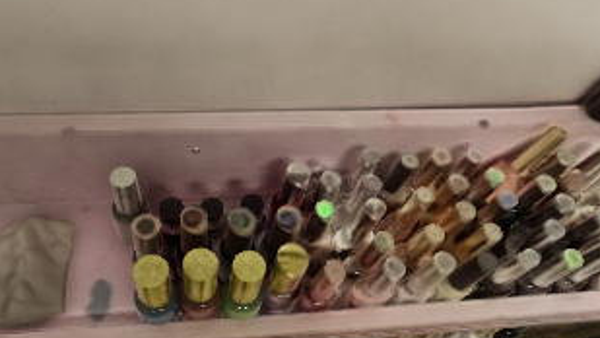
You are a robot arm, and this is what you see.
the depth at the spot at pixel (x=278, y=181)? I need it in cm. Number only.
38.0
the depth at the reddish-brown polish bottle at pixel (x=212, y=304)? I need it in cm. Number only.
29.2
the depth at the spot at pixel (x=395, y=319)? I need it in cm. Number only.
33.3
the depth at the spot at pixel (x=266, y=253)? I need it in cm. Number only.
32.0
